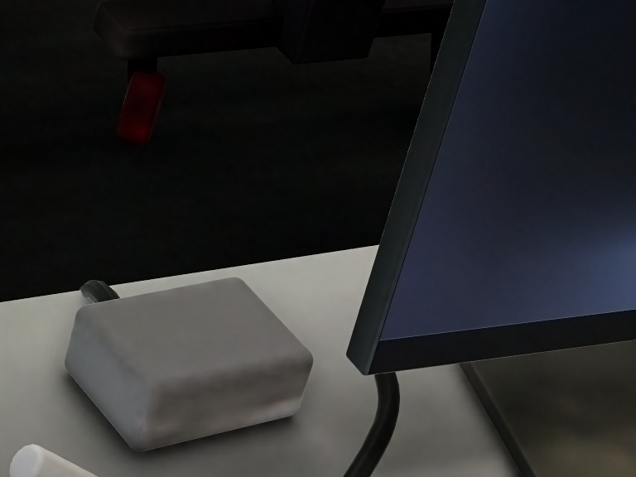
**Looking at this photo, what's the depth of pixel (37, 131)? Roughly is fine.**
7 feet.

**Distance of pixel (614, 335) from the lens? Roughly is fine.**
2 feet.

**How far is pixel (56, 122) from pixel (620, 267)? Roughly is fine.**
6 feet.

